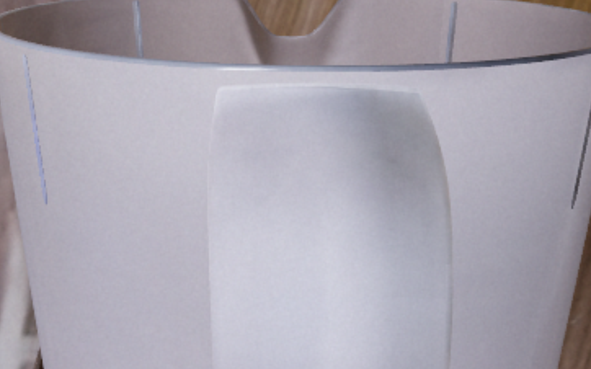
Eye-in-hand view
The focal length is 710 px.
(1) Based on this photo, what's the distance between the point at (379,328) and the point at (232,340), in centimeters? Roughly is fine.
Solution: 2 centimeters
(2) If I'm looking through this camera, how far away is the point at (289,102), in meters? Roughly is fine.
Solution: 0.11 meters
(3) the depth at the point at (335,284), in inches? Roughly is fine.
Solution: 4 inches
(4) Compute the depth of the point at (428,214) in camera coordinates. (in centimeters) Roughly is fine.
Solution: 10 centimeters
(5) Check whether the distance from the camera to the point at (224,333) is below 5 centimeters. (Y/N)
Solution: N
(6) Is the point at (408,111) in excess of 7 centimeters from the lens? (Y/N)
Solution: Y
